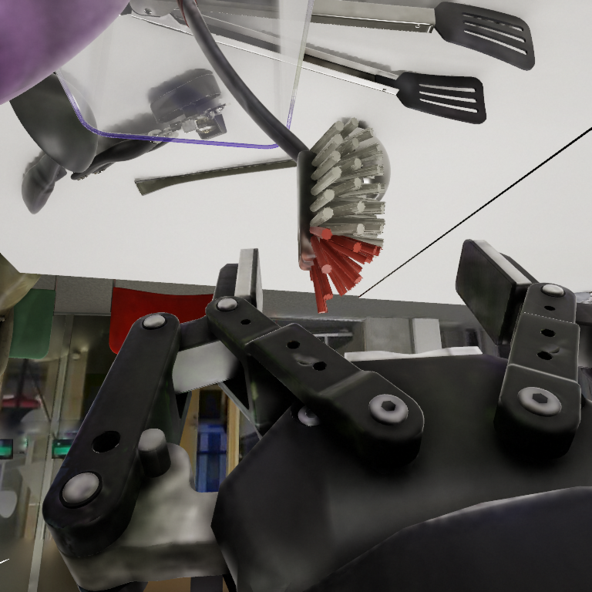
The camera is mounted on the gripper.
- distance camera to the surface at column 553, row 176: 22.5 inches
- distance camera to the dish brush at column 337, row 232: 7.4 inches
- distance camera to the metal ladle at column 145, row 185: 22.1 inches
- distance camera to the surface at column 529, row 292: 4.6 inches
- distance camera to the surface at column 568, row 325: 3.8 inches
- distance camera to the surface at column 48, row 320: 64.0 inches
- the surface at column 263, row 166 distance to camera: 20.6 inches
